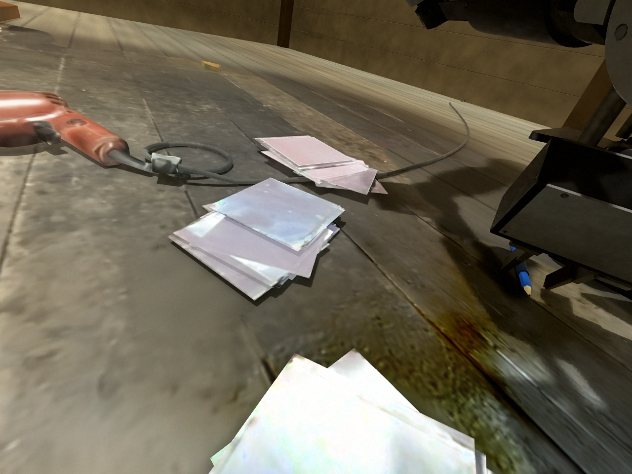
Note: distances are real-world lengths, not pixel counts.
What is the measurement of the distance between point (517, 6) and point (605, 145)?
37.8cm

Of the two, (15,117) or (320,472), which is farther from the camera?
(15,117)

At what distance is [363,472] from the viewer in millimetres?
154

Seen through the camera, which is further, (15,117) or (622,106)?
(15,117)

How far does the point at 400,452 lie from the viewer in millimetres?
165

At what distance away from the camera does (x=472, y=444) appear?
175 mm

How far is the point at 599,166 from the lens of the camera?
0.202 m

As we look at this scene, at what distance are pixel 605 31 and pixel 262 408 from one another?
0.273 m

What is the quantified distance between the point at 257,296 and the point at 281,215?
119 mm

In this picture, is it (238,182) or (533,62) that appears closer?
(238,182)

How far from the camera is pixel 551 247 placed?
0.253 m

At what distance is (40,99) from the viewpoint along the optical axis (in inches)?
15.75

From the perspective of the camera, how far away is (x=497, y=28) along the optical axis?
23.1 cm

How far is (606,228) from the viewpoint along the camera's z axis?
0.208m

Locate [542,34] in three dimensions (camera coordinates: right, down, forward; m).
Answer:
(0.141, -0.126, 0.187)

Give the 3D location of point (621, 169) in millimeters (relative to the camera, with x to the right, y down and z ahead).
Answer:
(203, -45, 200)

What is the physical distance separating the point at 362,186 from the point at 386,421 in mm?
343

